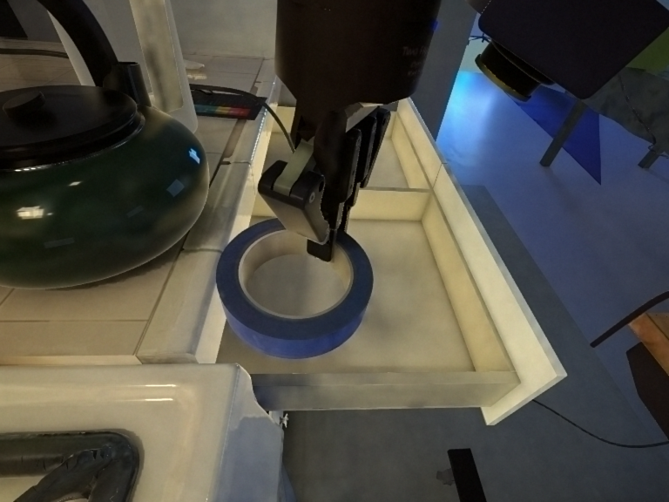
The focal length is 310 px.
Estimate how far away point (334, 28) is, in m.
0.120
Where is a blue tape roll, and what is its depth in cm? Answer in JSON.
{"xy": [325, 331], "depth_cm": 18.6}
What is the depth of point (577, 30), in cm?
7.5
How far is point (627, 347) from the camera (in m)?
1.315
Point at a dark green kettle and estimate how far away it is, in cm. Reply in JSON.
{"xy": [55, 223], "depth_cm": 19.9}
